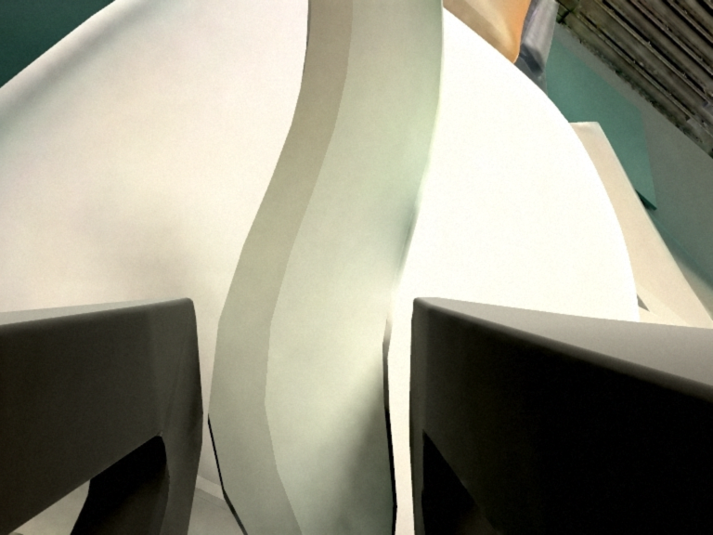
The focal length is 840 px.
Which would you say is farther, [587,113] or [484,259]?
[587,113]

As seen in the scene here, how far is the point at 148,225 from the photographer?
15.2 cm

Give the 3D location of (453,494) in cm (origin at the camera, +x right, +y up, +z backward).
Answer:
(0.7, -1.7, -6.5)

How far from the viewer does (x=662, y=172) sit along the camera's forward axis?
81.8cm

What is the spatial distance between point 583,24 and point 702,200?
0.292 meters

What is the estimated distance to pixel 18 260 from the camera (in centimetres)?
13.4

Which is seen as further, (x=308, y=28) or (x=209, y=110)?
(x=209, y=110)

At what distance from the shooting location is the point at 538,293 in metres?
0.206

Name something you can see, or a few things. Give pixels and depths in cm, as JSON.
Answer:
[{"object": "curved white bar", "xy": [310, 258], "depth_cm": 7.8}]

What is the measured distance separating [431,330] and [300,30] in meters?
0.177

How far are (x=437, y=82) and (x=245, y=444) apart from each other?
0.141 ft

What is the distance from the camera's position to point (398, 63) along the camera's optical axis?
8.9 centimetres

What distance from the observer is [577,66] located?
0.845 m

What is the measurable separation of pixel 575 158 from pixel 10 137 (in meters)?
0.185

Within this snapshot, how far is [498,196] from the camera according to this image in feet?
0.717

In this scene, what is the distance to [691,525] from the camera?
19mm

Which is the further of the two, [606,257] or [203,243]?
[606,257]

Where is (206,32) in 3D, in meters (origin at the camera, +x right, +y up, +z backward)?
(-0.035, 0.055, -0.198)
